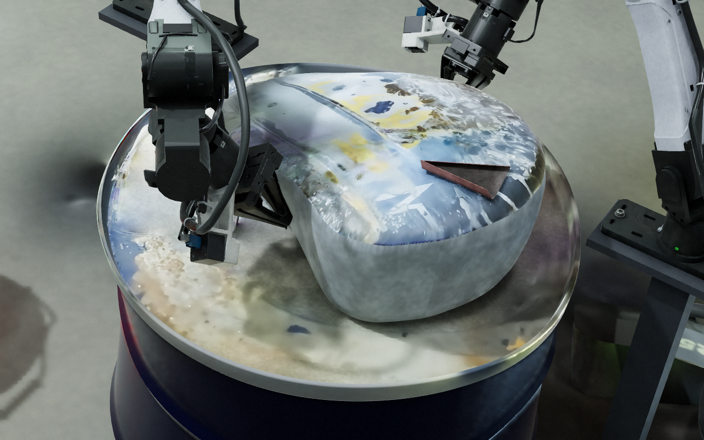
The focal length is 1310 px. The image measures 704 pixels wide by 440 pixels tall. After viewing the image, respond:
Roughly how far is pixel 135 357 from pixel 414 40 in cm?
57.0

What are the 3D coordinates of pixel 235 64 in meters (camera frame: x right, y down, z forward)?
(-0.118, -0.157, 1.324)

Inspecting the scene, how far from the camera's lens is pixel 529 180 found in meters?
1.481

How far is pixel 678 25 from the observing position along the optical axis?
150.0 centimetres

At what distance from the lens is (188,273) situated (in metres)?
1.541

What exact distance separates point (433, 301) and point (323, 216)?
0.164 meters

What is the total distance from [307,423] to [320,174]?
0.281m

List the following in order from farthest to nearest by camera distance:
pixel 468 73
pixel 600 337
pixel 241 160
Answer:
pixel 600 337, pixel 468 73, pixel 241 160

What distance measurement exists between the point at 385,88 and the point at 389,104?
6.0cm

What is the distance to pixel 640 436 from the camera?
1.802 metres

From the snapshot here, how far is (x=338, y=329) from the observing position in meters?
1.500

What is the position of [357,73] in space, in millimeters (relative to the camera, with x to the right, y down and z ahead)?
(8, -199, 1776)

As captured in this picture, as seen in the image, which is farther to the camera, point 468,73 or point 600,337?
point 600,337

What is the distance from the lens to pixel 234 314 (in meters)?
1.500

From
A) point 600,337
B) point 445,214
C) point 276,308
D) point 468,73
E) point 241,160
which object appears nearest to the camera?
point 241,160

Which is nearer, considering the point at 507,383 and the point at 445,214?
the point at 445,214

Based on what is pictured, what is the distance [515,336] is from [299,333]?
25.3cm

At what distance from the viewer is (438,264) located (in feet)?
4.702

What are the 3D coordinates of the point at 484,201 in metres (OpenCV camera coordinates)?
(0.147, -0.021, 1.441)

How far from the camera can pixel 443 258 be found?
142.9 cm

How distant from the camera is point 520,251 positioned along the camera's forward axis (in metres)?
1.534

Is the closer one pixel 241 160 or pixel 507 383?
pixel 241 160

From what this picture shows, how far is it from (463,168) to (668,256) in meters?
0.311
